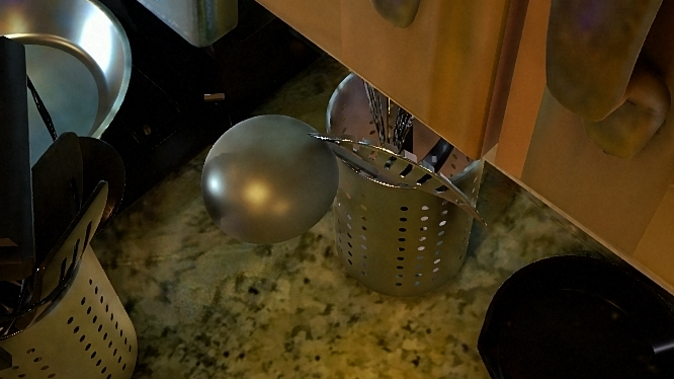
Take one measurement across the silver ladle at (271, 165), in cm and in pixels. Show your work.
Physical span ≈ 8.1 cm
Edge pixels: (238, 123), (316, 223)
Span in pixels = √((316 - 238)² + (223 - 123)²) = 127 px
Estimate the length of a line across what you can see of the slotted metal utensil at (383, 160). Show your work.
Physical span ≈ 9.7 cm
Edge pixels: (317, 132), (467, 197)
Span in pixels = √((467 - 317)² + (197 - 132)²) = 163 px
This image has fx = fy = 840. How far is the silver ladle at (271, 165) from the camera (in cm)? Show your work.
Distance from the camera = focal length · physical span / span in pixels = 840 · 8.1 / 127 = 53.6 cm
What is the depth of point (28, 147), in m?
0.40
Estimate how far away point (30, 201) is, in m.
0.38
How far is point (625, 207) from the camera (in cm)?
16.1
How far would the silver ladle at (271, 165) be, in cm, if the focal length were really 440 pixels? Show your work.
Distance from the camera = focal length · physical span / span in pixels = 440 · 8.1 / 127 = 28.1 cm
